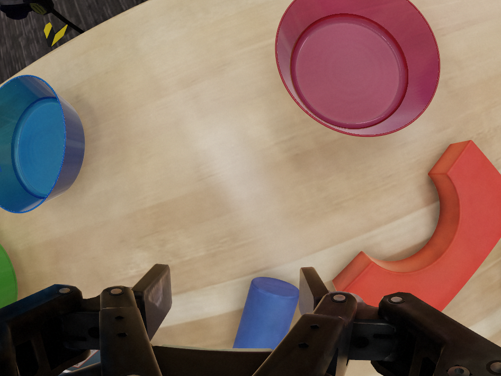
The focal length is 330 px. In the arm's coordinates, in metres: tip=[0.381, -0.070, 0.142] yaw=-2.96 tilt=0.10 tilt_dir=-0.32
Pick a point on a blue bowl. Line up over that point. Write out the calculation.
Blue bowl: at (34, 156)
Where the gripper would land: (253, 240)
Offset right in the picture ≈ -0.217 m
Offset up in the picture ≈ 0.065 m
Picture right, in the arm's axes = (cos(yaw), sin(yaw)) = (cos(-2.96), sin(-2.96)) = (-0.984, -0.181)
Picture up, in the arm's axes = (-sin(yaw), cos(yaw)) = (0.181, -0.984)
Move = offset right × picture right + offset up × picture up = -0.217 × (-0.984, -0.181) + 0.065 × (0.181, -0.984) = (0.225, -0.025) m
Target = tip + move = (0.381, -0.070) + (0.225, -0.025) = (0.606, -0.095) m
Distance to move = √(0.225² + (-0.025)²) = 0.226 m
Lined up to begin with (within 0.02 m)? 0.226 ≥ 0.02, so no
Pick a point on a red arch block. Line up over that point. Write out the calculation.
Red arch block: at (471, 180)
Where the gripper would land: (253, 240)
Offset right in the picture ≈ 0.164 m
Offset up in the picture ≈ 0.043 m
Picture right, in the arm's axes = (cos(yaw), sin(yaw)) = (cos(-2.96), sin(-2.96)) = (-0.984, -0.181)
Picture up, in the arm's axes = (-sin(yaw), cos(yaw)) = (0.181, -0.984)
Move = offset right × picture right + offset up × picture up = 0.164 × (-0.984, -0.181) + 0.043 × (0.181, -0.984) = (-0.154, -0.072) m
Target = tip + move = (0.381, -0.070) + (-0.154, -0.072) = (0.227, -0.142) m
Distance to move = √((-0.154)² + (-0.072)²) = 0.170 m
Lined up to begin with (within 0.02 m)? 0.170 ≥ 0.02, so no
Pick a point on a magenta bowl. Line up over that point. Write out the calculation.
Magenta bowl: at (358, 77)
Where the gripper would land: (253, 240)
Offset right in the picture ≈ 0.084 m
Offset up in the picture ≈ 0.128 m
Picture right, in the arm's axes = (cos(yaw), sin(yaw)) = (cos(-2.96), sin(-2.96)) = (-0.984, -0.181)
Picture up, in the arm's axes = (-sin(yaw), cos(yaw)) = (0.181, -0.984)
Move = offset right × picture right + offset up × picture up = 0.084 × (-0.984, -0.181) + 0.128 × (0.181, -0.984) = (-0.059, -0.141) m
Target = tip + move = (0.381, -0.070) + (-0.059, -0.141) = (0.322, -0.211) m
Distance to move = √((-0.059)² + (-0.141)²) = 0.153 m
Lined up to begin with (within 0.02 m)? 0.153 ≥ 0.02, so no
